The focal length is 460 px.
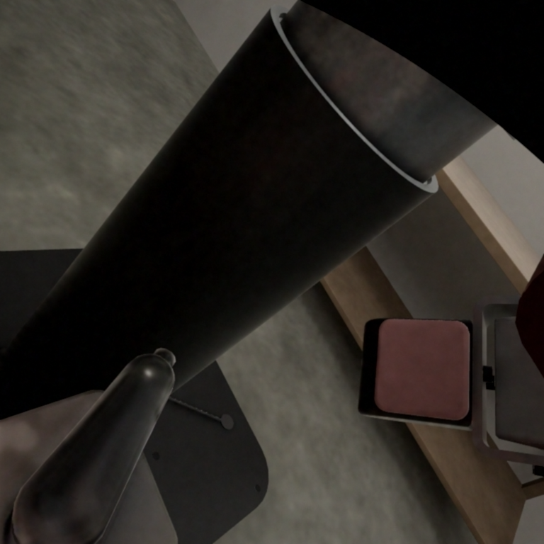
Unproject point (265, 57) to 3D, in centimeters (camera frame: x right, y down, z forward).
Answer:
(-0.4, -12.6, 27.0)

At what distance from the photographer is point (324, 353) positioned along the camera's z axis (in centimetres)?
190.7

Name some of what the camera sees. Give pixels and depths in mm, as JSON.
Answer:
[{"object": "dark grey tapered handle", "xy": [113, 423], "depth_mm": 175}]

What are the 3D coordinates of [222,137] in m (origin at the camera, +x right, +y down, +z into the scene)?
(-0.031, -0.085, 0.290)

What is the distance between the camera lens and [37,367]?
442 mm

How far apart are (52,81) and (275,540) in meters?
1.714

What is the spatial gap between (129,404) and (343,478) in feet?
5.066

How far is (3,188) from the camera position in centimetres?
128.3

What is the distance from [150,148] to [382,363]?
76.46 inches

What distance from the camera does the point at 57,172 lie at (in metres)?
1.458

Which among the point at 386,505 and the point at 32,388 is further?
the point at 386,505

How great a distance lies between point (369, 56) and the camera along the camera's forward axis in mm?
245

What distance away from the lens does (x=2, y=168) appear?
1.319m

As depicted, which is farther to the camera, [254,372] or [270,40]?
[254,372]

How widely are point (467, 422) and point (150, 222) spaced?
277mm

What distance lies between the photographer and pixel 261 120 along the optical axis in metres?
0.272

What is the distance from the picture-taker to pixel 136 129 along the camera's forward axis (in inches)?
75.21
